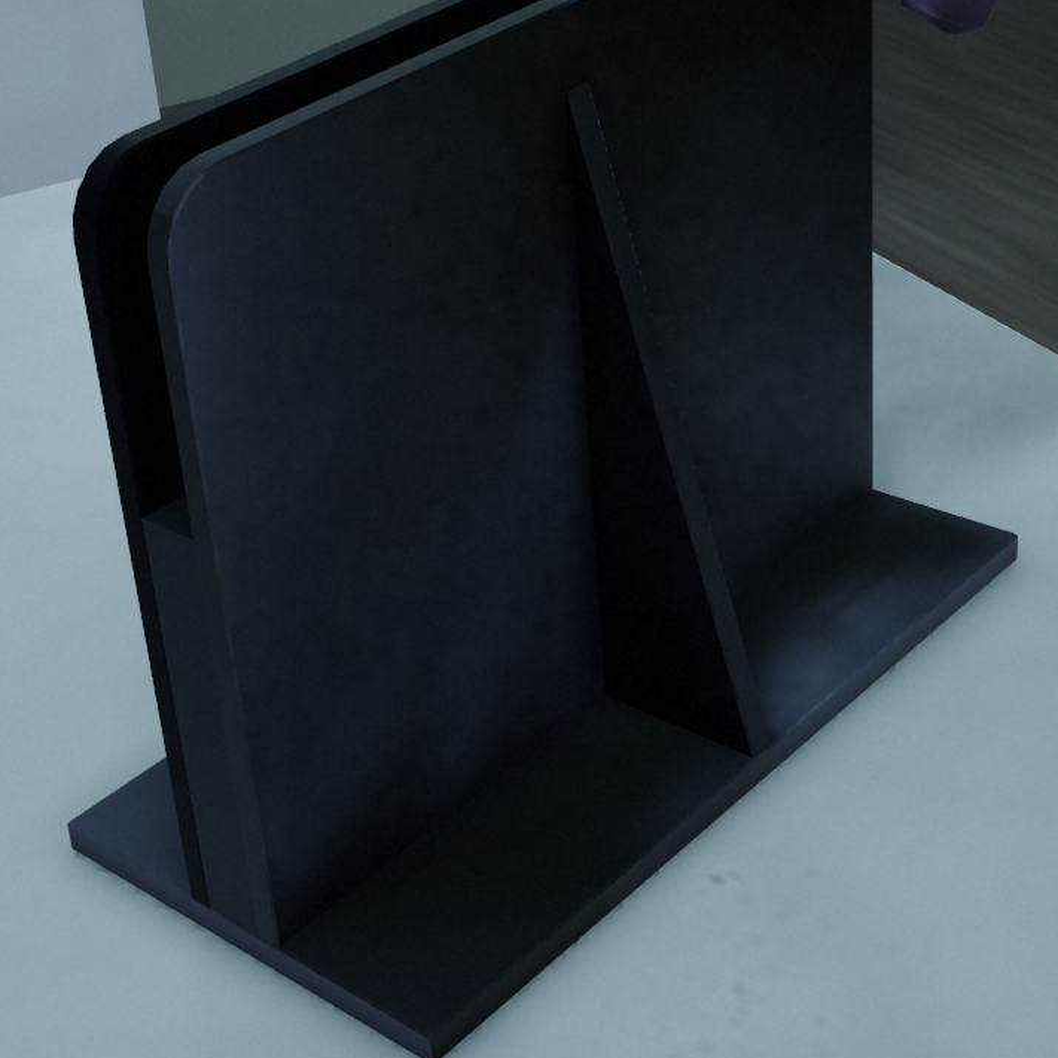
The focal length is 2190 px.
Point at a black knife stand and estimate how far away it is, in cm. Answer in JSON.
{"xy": [585, 490], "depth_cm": 34.5}
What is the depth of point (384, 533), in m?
0.31
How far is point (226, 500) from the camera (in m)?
0.29
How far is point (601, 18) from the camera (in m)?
0.32
